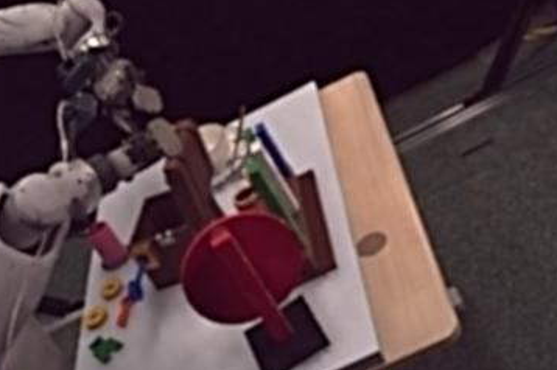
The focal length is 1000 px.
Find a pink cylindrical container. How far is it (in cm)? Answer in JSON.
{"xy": [105, 246], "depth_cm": 177.5}
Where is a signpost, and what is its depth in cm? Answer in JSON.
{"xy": [279, 338], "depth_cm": 136.8}
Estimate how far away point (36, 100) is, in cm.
318.3
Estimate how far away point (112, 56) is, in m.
1.75
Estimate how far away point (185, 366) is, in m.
1.47
